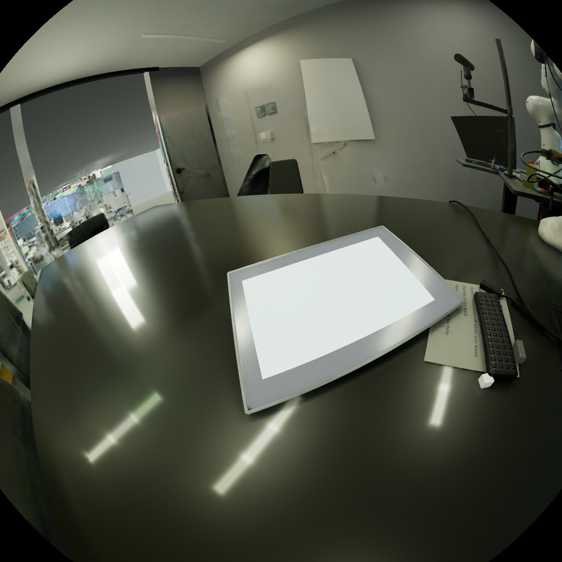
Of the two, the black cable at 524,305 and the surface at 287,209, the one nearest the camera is the black cable at 524,305.
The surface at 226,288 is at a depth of 47.0 cm.
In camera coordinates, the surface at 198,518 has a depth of 13.5 cm.
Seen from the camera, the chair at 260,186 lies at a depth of 128.6 cm.
